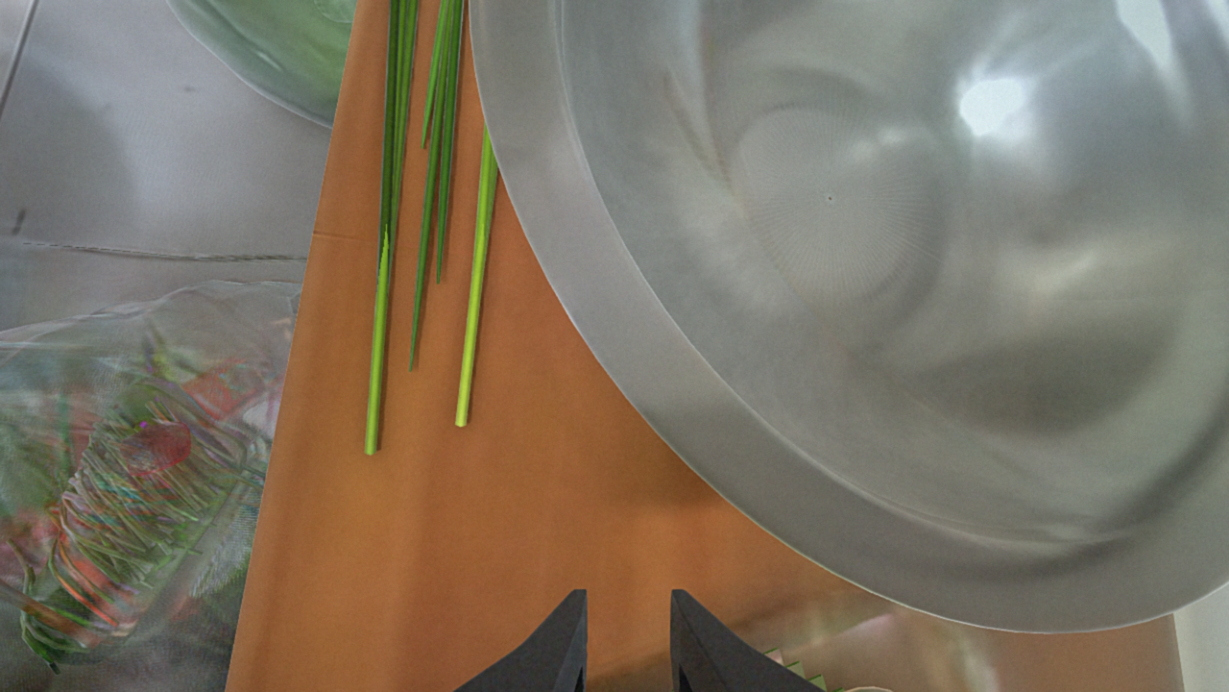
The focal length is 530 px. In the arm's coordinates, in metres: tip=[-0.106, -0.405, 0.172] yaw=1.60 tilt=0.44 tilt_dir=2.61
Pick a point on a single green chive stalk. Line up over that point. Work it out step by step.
Single green chive stalk: at (490, 182)
Going straight down, the gripper lands at: (559, 540)
Offset right in the image ≈ -0.033 m
Offset up in the image ≈ 0.145 m
Image right, in the arm's axes = (cos(yaw), sin(yaw)) = (cos(1.60), sin(1.60)) = (-0.029, 1.000)
Image up, in the arm's axes = (-sin(yaw), cos(yaw)) = (-1.000, -0.029)
Move = offset right * image right + offset up * image up = -0.033 * (-0.029, 1.000) + 0.145 * (-1.000, -0.029) = (-0.144, -0.037) m
Goal = tip + move = (-0.106, -0.405) + (-0.144, -0.037) = (-0.250, -0.442) m
Length of the move = sqrt((-0.144)^2 + (-0.037)^2) = 0.149 m
Lined up before moving (within 0.02 m)? 0.149 >= 0.02, so no
